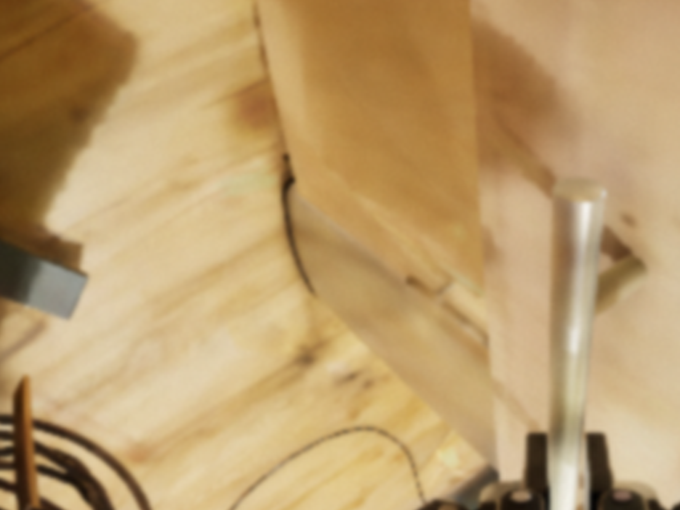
Q: Say how much deeper pixel (35, 128) sits than pixel (678, 413). I need it in cm. Return JSON.
A: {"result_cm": 57.5}
Q: Which of these is closer to the viewer: pixel (102, 468) or pixel (38, 78)? Return JSON.
A: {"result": "pixel (38, 78)"}
Q: Given 200 centimeters, is pixel (258, 152) nearer the camera than that? Return JSON.
A: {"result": true}
Q: For pixel (415, 487) and pixel (676, 304), which is farther from the camera? Return JSON.
A: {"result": "pixel (415, 487)"}
Q: Compute the norm of the vector from pixel (35, 128) to pixel (38, 78). I need it in cm. Return JSON.
A: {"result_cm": 6.5}
Q: If you stretched a string from pixel (258, 152) straight to pixel (676, 304), how long would it be? I need it in cm. Return JSON.
A: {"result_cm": 82.8}
